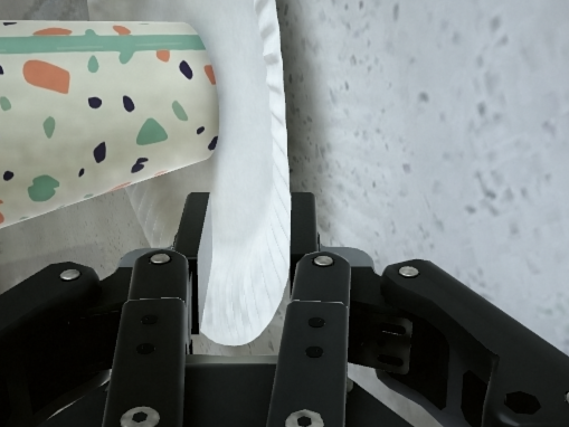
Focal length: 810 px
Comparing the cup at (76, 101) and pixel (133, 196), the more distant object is pixel (133, 196).
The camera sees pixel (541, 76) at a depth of 16.7cm.
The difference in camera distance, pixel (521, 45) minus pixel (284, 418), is 4.6cm.
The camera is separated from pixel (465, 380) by 15.6cm.
